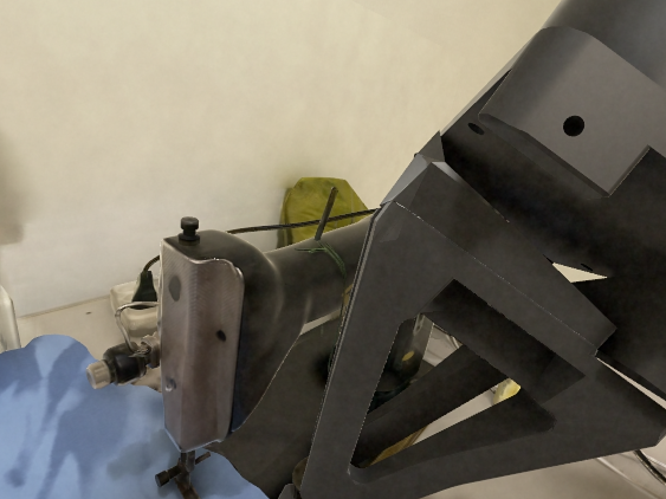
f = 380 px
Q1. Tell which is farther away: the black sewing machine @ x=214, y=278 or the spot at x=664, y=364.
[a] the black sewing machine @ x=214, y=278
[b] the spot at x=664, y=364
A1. a

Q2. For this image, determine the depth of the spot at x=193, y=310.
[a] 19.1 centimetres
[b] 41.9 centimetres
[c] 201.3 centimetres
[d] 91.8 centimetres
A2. a

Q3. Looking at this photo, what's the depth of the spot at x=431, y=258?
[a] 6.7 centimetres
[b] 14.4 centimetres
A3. a

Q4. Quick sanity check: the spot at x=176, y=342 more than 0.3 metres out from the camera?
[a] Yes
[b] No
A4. b

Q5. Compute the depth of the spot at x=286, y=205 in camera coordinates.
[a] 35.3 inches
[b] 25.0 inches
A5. b

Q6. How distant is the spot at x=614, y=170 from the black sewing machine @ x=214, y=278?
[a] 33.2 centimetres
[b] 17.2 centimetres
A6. b

